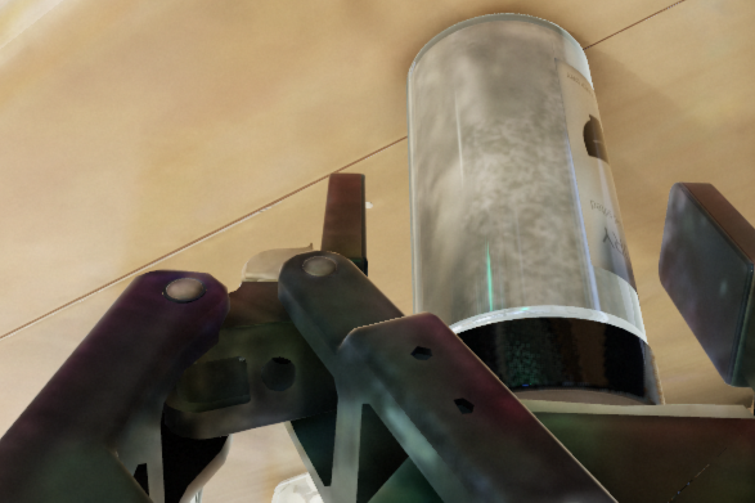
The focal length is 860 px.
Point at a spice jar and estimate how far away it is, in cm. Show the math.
Location: (526, 128)
Edge pixels: (409, 182), (612, 176)
Apparent size = sqrt((612 - 409)^2 + (182 - 176)^2) = 203 px
True size ≈ 4.1 cm
Distance from the camera = focal length * true size / apparent size = 860 * 4.1 / 203 = 17.4 cm
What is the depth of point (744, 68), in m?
0.203
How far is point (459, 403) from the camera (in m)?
0.087
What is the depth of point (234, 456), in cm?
40.6
